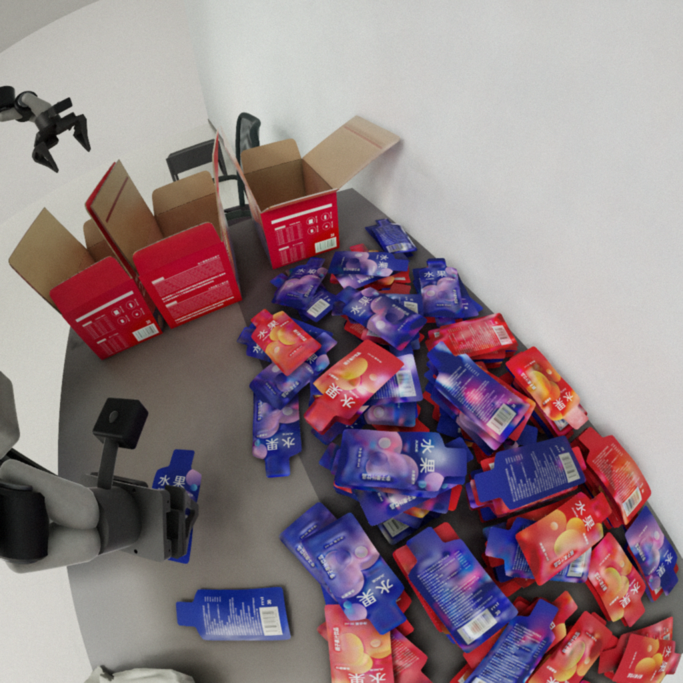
distance the heaped red sachet at (558, 541) and the heaped blue sachet at (383, 308)
38.0cm
Estimate the camera's range to the open cardboard box at (287, 219).
59.0cm
Which is nearer to the camera, would you say: the heaped blue sachet at (383, 308) or the heaped red sachet at (558, 541)?
The heaped red sachet
Distance between the point at (111, 513) and the point at (503, 257) please
58.1cm
Less than 40cm from the camera: is that where the point at (111, 513) is? Reply YES or NO.
YES
Work out how far the open cardboard box at (287, 219) is from the point at (612, 337).
55.3cm
